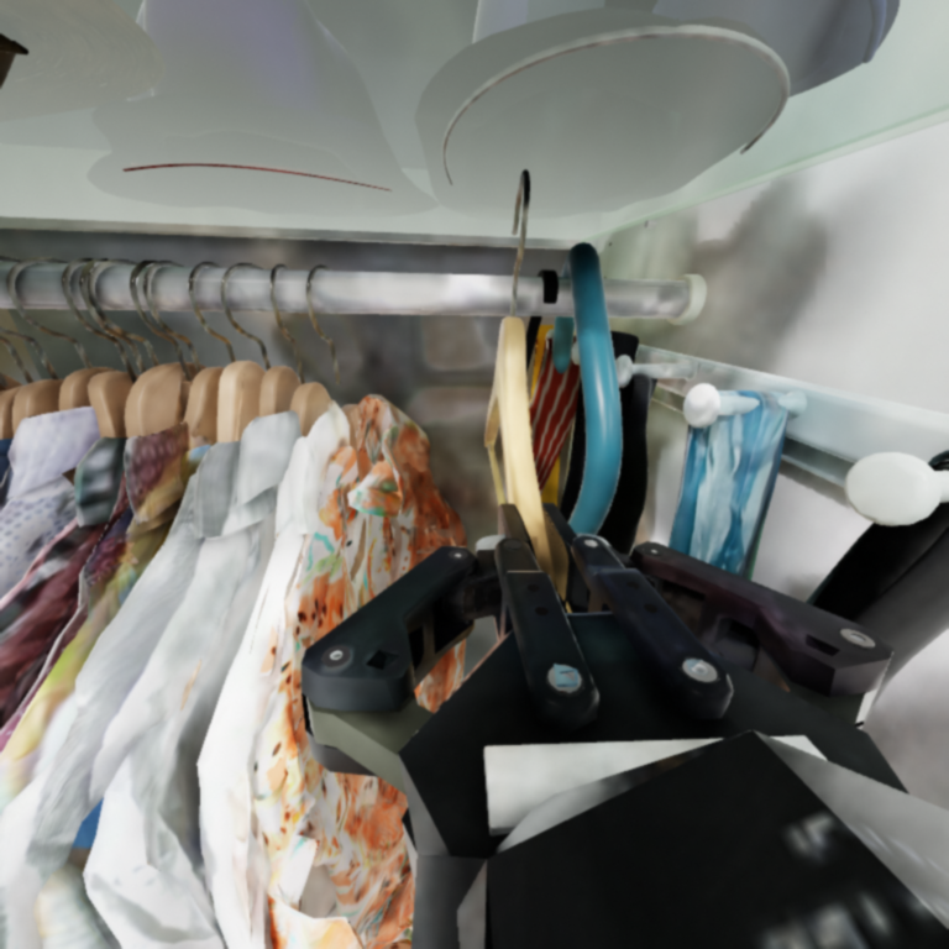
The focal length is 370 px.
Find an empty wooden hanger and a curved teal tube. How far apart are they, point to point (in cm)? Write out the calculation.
Empty wooden hanger: pixel (520, 446), depth ≈ 18.3 cm
Curved teal tube: pixel (593, 337), depth ≈ 20.4 cm
Gap across the image ≈ 7.5 cm
Depth gap = 20.4 - 18.3 = 2.1 cm
Distance = √(gap across the image² + depth gap²) = √(7.5² + 2.1²) = 7.8 cm
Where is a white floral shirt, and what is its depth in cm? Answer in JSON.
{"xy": [242, 855], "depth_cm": 17.6}
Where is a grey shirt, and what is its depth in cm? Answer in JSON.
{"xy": [168, 640], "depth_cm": 18.0}
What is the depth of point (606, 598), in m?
0.096
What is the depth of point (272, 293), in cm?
22.5
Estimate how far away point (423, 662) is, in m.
0.101
